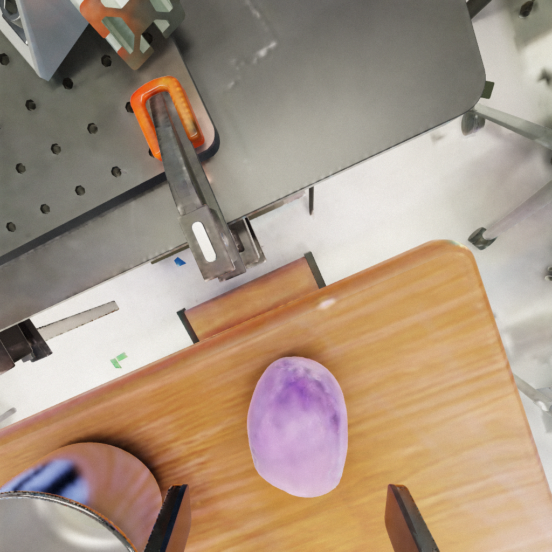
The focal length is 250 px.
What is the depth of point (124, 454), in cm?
17.1
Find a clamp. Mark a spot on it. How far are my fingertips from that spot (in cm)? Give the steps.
Where the fingertips would meet: at (286, 474), depth ≈ 11.3 cm
Clamp: at (213, 254), depth ≈ 11.6 cm
Forward = object depth - fingertip depth = 11.6 - 11.3 = 0.3 cm
Right of the fingertips ≈ -3.4 cm
Down from the fingertips ≈ -10.1 cm
Straight-line distance = sqrt(forward^2 + right^2 + down^2) = sqrt(0.3^2 + (-3.4)^2 + (-10.1)^2) = 10.7 cm
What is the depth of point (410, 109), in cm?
14.7
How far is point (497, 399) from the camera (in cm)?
16.9
